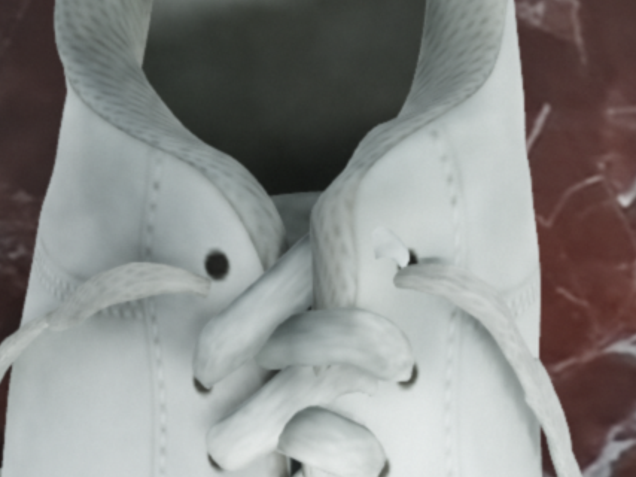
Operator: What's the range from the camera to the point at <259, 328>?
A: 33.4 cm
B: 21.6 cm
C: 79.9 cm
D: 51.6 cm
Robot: B
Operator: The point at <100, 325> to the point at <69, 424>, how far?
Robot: 1.7 cm
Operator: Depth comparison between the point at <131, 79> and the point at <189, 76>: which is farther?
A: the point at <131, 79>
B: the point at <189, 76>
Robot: B
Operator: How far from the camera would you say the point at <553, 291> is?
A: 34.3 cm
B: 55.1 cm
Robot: A
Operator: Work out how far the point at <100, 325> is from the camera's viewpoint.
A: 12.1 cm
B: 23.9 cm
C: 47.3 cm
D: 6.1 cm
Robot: B
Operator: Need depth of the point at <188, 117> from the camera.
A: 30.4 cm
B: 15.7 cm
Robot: A
